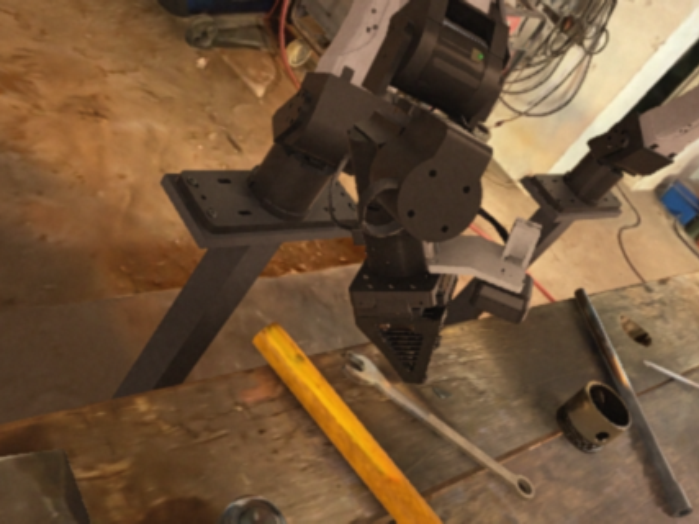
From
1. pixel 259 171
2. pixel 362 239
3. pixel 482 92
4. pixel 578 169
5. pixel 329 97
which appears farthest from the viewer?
pixel 578 169

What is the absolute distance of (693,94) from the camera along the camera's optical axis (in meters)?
1.081

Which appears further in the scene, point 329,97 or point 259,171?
point 259,171

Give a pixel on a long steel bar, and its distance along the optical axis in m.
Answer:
[670,487], 0.810 m

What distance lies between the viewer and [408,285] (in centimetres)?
59.2

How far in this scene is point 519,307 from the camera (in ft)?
1.924

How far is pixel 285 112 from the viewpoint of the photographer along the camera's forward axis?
2.352 ft

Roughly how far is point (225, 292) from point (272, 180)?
148 mm

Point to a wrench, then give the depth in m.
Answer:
(503, 474), 0.697 m

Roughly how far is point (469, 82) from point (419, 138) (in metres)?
0.068

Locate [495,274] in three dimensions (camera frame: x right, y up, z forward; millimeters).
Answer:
(104, -9, 585)

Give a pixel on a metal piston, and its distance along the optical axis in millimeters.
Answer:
[591, 431], 777 millimeters

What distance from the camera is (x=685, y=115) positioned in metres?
1.083

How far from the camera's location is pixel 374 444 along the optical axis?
60.5 cm

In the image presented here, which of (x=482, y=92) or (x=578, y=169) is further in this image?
(x=578, y=169)

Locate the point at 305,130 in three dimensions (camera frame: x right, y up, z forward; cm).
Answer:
(-3.7, 10.9, 67.7)

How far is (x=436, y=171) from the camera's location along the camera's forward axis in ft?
1.641

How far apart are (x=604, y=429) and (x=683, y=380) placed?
0.892 ft

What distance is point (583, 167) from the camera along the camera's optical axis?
1.204 meters

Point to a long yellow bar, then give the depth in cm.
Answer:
(359,439), 60.3 cm

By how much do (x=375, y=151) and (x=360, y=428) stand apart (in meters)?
0.205
